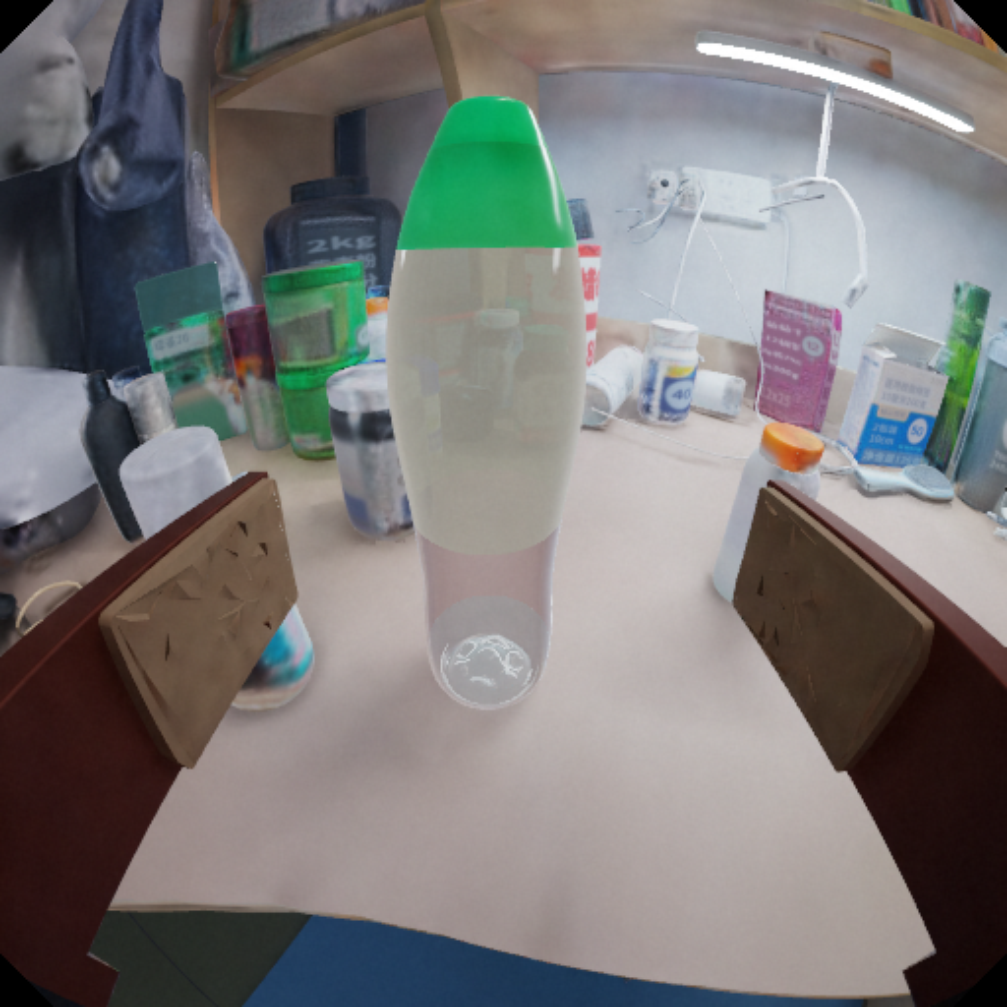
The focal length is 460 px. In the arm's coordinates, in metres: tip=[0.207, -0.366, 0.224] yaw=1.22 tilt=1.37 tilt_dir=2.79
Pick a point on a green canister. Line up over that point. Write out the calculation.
Green canister: at (323, 297)
Going straight down, the gripper lands at: (509, 831)
Offset right in the picture: about -0.150 m
Offset up in the picture: about 0.309 m
Picture right, in the arm's axes = (cos(yaw), sin(yaw)) = (cos(1.22), sin(1.22)) = (0.344, 0.939)
Picture up, in the arm's axes = (-sin(yaw), cos(yaw)) = (-0.939, 0.344)
Move = offset right * picture right + offset up * picture up = -0.150 * (0.344, 0.939) + 0.309 * (-0.939, 0.344) = (-0.342, -0.035) m
Goal = tip + move = (0.207, -0.366) + (-0.342, -0.035) = (-0.135, -0.401) m
Length of the move = sqrt((-0.342)^2 + (-0.035)^2) = 0.344 m
Lined up before moving (within 0.02 m)? 0.344 >= 0.02, so no
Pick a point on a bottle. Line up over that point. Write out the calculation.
Bottle: at (461, 337)
Going straight down, the gripper lands at: (509, 831)
Offset right in the picture: about -0.013 m
Offset up in the picture: about 0.059 m
Picture right, in the arm's axes = (cos(yaw), sin(yaw)) = (cos(1.22), sin(1.22)) = (0.344, 0.939)
Picture up, in the arm's axes = (-sin(yaw), cos(yaw)) = (-0.939, 0.344)
Move = offset right * picture right + offset up * picture up = -0.013 * (0.344, 0.939) + 0.059 * (-0.939, 0.344) = (-0.060, 0.008) m
Goal = tip + move = (0.207, -0.366) + (-0.060, 0.008) = (0.147, -0.358) m
Length of the move = sqrt((-0.060)^2 + 0.008^2) = 0.061 m
Lined up before moving (within 0.02 m)? 0.061 >= 0.02, so no
